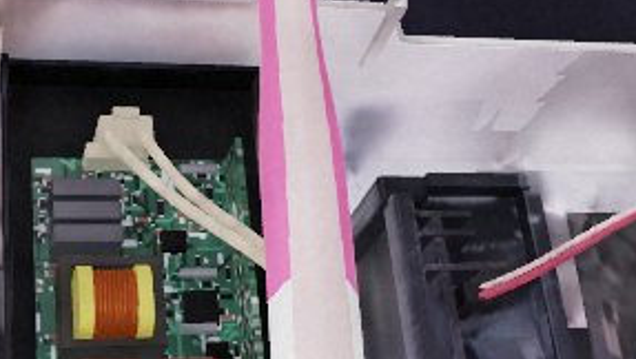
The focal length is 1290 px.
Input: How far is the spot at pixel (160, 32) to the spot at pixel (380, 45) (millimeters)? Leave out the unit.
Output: 54
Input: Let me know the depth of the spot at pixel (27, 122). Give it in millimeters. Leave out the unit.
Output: 297
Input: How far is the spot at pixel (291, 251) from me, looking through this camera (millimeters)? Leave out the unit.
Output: 153
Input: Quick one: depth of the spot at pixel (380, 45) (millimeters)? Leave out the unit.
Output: 312
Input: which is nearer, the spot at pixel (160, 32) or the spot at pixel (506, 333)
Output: spot at pixel (506, 333)
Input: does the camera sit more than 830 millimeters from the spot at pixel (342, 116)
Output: no
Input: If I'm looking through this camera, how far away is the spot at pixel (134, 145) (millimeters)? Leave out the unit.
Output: 286
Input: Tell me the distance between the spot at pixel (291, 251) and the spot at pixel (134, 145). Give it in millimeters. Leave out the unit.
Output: 139
